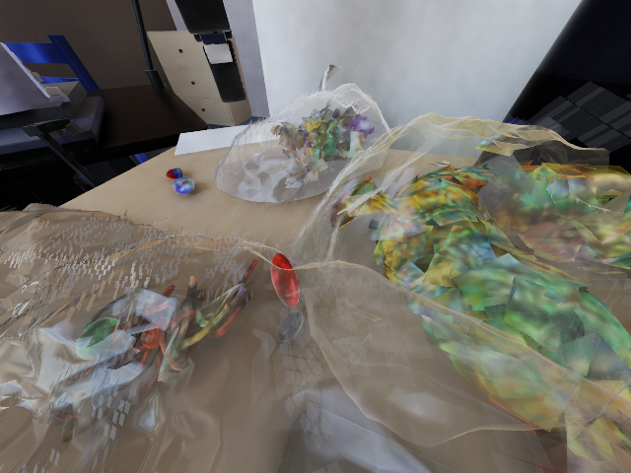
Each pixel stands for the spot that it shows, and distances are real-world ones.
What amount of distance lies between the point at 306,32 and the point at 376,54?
11.3cm

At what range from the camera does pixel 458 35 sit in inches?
9.73

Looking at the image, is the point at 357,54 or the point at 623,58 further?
the point at 357,54

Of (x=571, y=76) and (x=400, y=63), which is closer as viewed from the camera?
(x=571, y=76)

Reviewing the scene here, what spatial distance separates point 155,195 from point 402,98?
15.10 inches

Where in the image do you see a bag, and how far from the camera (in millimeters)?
(268, 160), 171 millimeters

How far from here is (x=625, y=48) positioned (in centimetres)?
11.5

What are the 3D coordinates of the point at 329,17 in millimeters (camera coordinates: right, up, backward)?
(21, 316, -268)

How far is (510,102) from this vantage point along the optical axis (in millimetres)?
277

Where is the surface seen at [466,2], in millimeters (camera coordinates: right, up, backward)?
(185, 286, -228)

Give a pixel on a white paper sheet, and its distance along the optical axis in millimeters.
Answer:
(197, 145), 290 millimeters

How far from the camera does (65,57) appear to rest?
43.24 inches

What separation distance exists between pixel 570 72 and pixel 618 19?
0.083ft

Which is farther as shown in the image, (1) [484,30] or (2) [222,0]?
(1) [484,30]

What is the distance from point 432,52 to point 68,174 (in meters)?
0.67

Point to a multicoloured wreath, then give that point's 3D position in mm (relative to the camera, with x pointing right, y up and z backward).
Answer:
[542, 284], at (62, -13, -51)

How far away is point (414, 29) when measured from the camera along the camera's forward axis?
0.25 metres

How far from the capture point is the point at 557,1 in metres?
0.21

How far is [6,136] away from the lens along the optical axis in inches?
12.32

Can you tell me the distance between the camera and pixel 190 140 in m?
0.30
